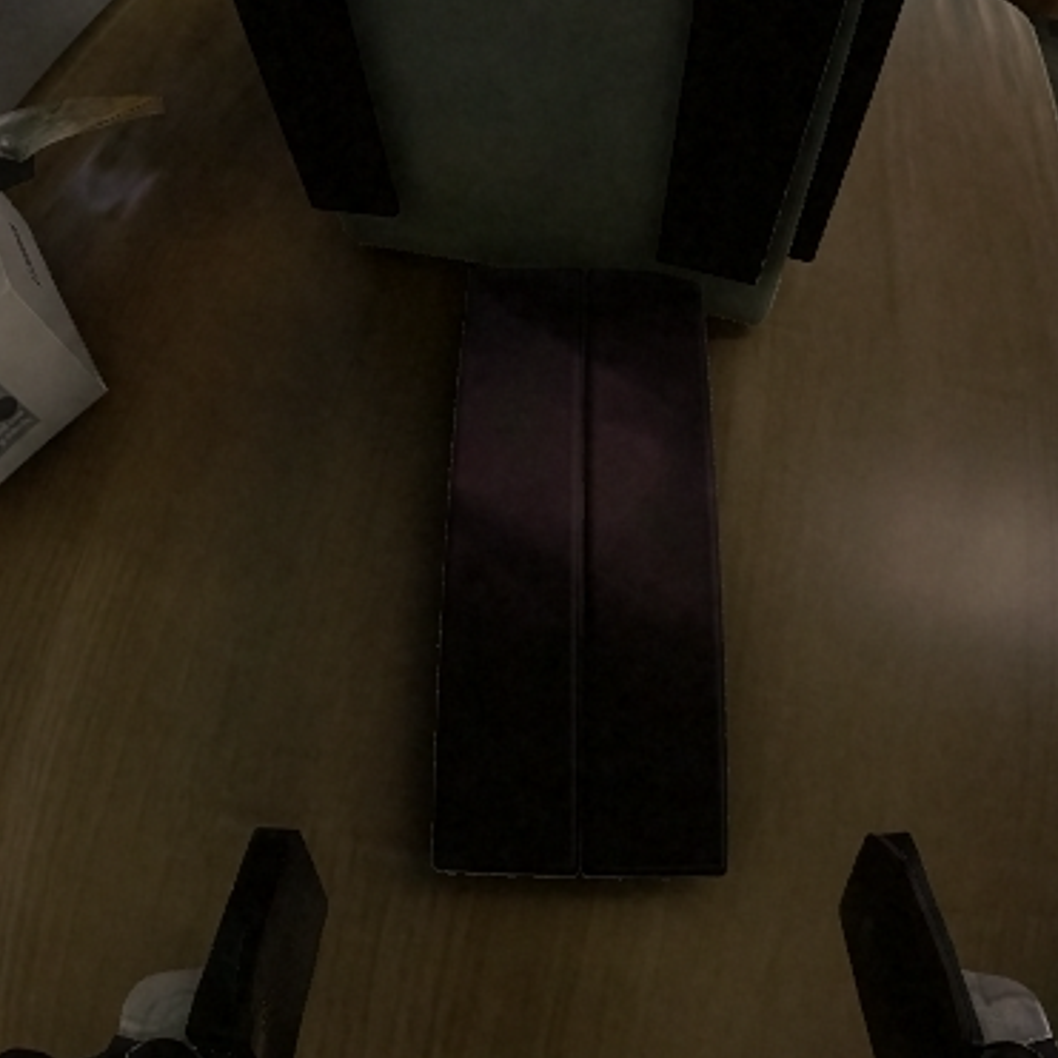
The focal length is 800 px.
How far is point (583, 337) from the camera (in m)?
0.20
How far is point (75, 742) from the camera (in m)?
0.18
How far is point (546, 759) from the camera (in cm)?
16.9
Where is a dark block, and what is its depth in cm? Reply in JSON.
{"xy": [623, 446], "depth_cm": 19.0}
